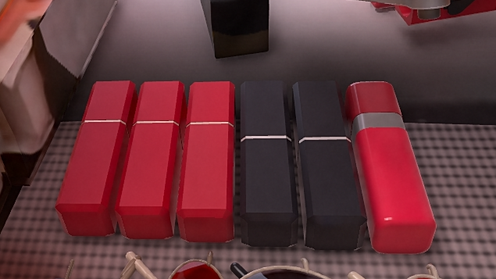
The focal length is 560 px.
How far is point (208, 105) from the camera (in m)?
0.245
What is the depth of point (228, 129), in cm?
23.3
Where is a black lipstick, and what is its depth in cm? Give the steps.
Position in the image: (270, 123)
Endpoints: (240, 111), (288, 110)
Span in pixels = √((288 − 240)² + (111 − 110)²) = 48 px
Physical span ≈ 2.1 cm
Distance = focal length × physical span ÷ span in pixels = 560 × 2.1 ÷ 48 = 24.5 cm
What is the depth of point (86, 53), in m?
0.312
